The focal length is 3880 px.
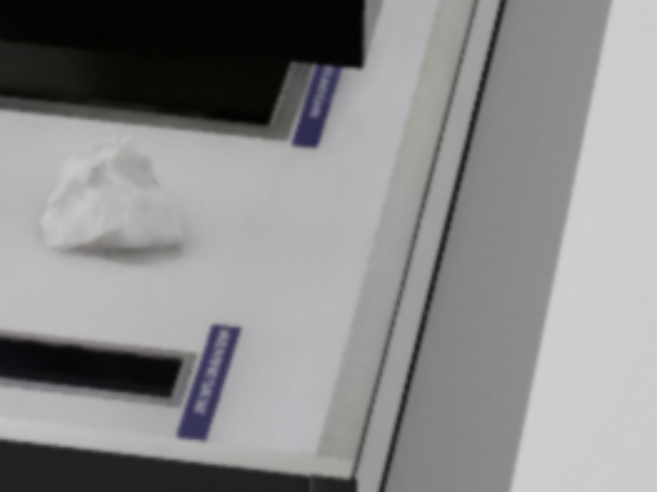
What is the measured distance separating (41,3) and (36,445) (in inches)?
15.29

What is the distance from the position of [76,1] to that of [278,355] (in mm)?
566

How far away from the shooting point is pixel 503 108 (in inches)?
146.17

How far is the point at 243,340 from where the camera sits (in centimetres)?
312.6

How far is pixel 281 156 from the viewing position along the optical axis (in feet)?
10.953

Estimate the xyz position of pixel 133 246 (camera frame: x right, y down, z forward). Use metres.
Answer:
(-0.162, 0.000, 3.223)

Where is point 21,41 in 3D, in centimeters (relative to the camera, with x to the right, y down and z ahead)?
(-28.1, -18.7, 354.5)

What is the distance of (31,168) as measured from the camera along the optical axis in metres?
3.318

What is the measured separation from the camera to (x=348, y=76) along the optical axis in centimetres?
344.1

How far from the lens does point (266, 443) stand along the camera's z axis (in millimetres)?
3020

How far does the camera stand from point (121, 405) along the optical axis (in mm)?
3055

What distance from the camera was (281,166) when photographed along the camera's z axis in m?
3.326

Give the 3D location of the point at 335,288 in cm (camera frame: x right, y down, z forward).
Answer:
(0.6, 3.5, 318.5)

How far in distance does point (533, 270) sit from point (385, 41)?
869 mm

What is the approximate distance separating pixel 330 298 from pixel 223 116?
54.4cm

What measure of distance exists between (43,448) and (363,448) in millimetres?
236

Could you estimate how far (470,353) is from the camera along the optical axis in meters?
3.655
